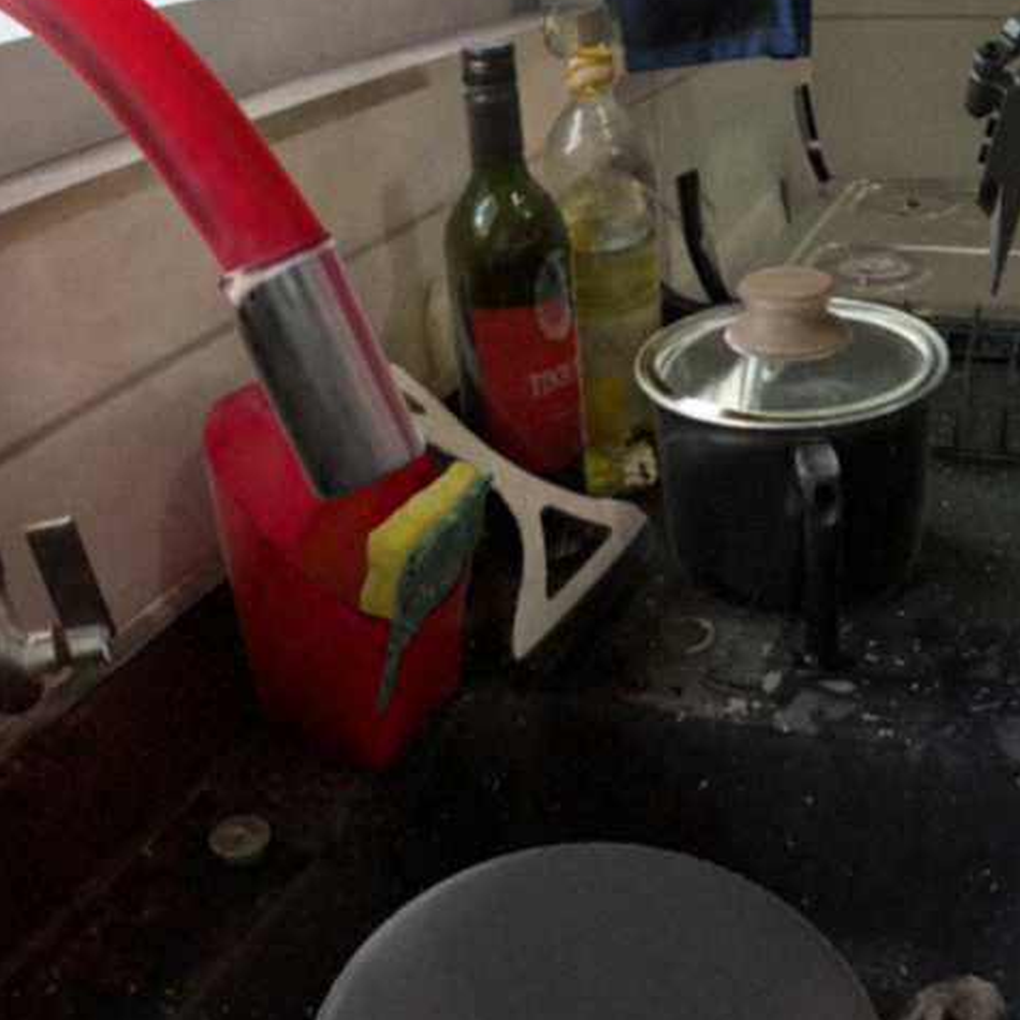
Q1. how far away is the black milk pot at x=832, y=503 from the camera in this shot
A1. around 55.5 cm

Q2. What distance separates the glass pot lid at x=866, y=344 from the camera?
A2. around 63.5 cm

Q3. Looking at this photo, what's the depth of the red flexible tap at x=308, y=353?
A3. around 22.4 cm

